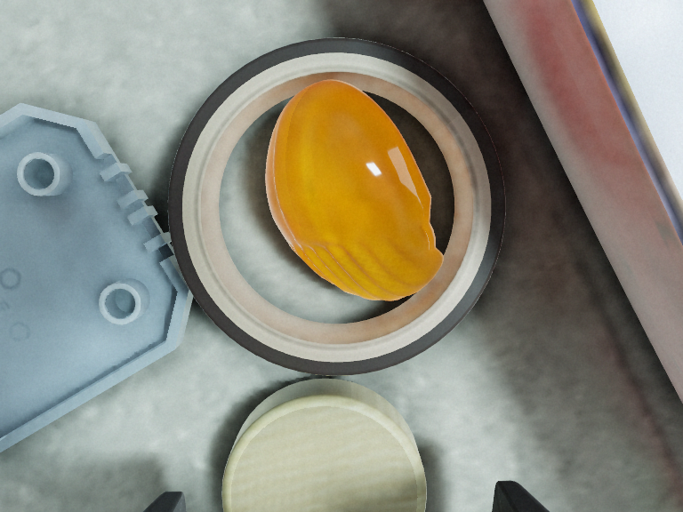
For the jaws to point directly at the tape roll at (201,172), the camera frame direction is up.
The gripper's vertical error to the surface at (163,54), expressed in its own frame, is 6.1 cm up.
Your fingertips get to the surface at (553,112) if you move the hand 3.1 cm to the right, 5.6 cm up and 2.1 cm forward.
For alignment with the tape roll at (201,172), the direction of travel is left.
To grasp the surface at (216,428), the jaws have to slide left.
The fingertips would come level with the tape roll at (201,172) after a forward move of 1.8 cm.
